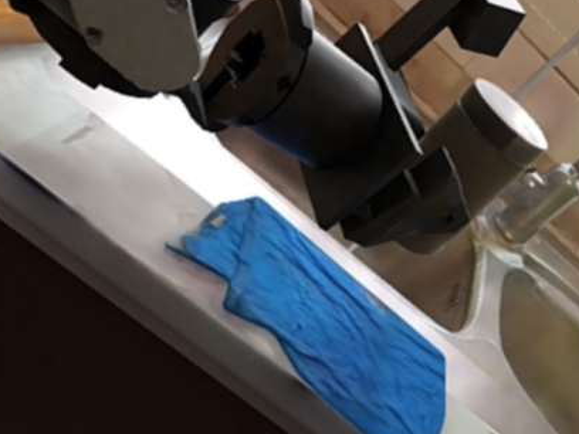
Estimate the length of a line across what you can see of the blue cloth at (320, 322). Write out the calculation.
Actual size ≈ 21.8 cm
Edges: (202, 221), (442, 427)
Size in the image = √((442 − 202)² + (427 − 221)²) = 316 px
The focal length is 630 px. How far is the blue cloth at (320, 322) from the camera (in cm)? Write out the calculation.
Distance from the camera = focal length × actual size / size in the image = 630 × 21.8 / 316 = 43.5 cm
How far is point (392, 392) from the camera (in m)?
0.43
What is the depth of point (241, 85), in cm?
28.2
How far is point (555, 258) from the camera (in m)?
0.84
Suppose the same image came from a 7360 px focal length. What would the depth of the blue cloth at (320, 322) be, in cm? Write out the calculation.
Distance from the camera = focal length × actual size / size in the image = 7360 × 21.8 / 316 = 507.7 cm
